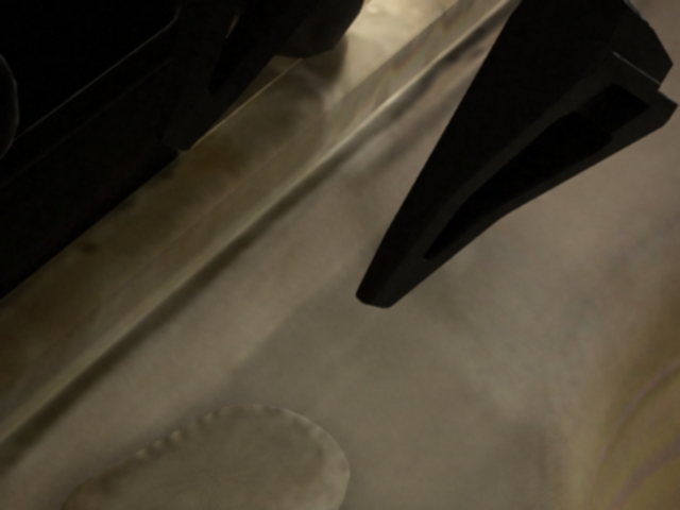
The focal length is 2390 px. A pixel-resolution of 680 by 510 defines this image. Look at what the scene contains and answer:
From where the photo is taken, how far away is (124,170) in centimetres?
58.6

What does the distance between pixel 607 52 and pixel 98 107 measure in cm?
13.4

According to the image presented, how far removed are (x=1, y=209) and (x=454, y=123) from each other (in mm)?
115

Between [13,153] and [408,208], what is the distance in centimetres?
9.4

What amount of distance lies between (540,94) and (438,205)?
3.5 cm

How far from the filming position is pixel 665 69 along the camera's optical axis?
1.659 ft

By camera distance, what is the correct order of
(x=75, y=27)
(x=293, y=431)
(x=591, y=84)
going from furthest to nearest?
(x=75, y=27) → (x=293, y=431) → (x=591, y=84)

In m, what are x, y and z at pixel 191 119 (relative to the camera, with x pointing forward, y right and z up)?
(0.534, -0.033, 0.030)

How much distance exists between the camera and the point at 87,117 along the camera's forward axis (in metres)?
0.548

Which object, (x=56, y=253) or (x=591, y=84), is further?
(x=56, y=253)

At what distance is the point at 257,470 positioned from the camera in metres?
0.544

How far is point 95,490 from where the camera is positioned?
1.731 ft

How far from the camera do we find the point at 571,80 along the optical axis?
471 millimetres

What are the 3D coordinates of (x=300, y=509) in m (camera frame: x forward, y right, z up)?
(0.540, -0.009, -0.057)

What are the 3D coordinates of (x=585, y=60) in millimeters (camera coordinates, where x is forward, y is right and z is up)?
(470, 48, 38)

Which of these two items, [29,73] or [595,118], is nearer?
[595,118]

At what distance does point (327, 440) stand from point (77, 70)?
13.4 cm

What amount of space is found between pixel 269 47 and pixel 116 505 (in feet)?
0.358

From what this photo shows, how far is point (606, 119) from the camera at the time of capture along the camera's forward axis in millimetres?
514

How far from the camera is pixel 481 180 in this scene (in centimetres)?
49.5

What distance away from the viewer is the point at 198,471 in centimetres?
53.9

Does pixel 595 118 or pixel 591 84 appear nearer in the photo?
pixel 591 84

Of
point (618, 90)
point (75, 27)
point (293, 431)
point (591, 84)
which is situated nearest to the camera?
point (591, 84)
